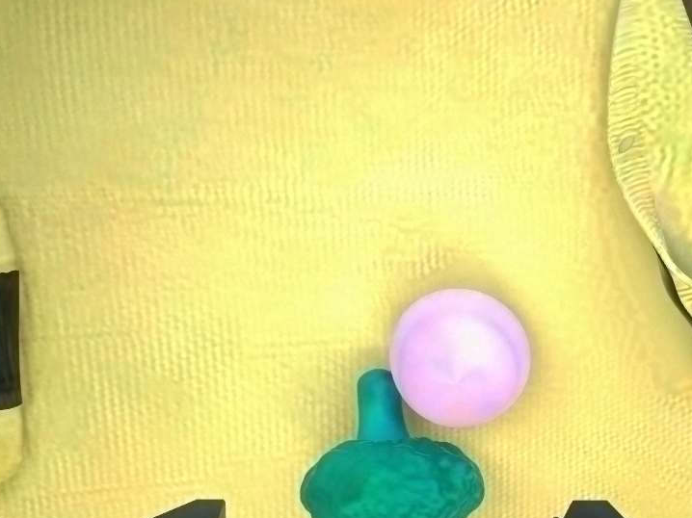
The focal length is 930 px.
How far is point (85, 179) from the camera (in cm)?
30.0
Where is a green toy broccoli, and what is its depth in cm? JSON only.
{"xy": [393, 505], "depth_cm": 26.6}
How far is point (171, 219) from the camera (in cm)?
30.0
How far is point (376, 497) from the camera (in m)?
0.266
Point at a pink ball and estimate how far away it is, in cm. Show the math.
Pixel: (440, 334)
Edges: (389, 358), (530, 358)
Span in pixels = 530 - 389 = 141 px
Real span: about 4.2 cm
Distance from the camera = focal length * real span / span in pixels = 930 * 4.2 / 141 = 27.7 cm
